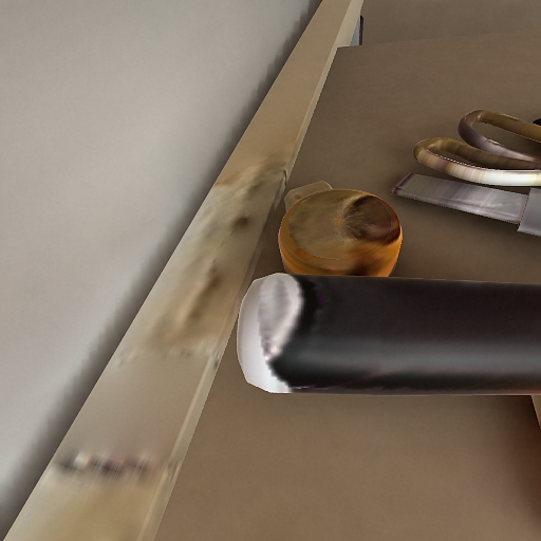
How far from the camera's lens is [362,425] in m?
0.141

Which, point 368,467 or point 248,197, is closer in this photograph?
point 368,467

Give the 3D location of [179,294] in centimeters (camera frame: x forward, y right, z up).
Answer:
(19.1, -5.7, -1.5)

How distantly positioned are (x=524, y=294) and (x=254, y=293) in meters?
0.097

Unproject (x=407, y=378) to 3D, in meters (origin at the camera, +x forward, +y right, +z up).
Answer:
(0.104, 0.047, -0.037)

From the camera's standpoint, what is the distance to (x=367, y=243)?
0.533ft

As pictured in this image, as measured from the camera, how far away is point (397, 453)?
132 mm

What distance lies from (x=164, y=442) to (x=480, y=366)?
132 millimetres

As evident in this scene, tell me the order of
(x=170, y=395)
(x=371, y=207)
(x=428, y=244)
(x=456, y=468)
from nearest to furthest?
(x=456, y=468)
(x=170, y=395)
(x=371, y=207)
(x=428, y=244)

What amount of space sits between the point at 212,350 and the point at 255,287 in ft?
0.208

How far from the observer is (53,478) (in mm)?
137

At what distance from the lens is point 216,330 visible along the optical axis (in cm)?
17.1

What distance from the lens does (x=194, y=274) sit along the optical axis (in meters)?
0.199

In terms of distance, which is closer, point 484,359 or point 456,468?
point 484,359

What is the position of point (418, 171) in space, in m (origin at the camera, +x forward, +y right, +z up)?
(0.247, 0.120, 0.080)

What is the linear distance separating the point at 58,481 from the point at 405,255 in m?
0.218

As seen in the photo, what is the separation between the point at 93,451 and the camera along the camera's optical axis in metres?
0.141

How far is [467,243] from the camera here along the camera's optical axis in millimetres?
195

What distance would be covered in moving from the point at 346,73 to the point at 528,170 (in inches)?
11.37

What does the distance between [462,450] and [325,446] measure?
5.7 centimetres

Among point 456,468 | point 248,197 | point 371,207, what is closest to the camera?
point 456,468

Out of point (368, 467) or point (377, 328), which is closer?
point (377, 328)

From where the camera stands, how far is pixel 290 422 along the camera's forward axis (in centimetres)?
14.6
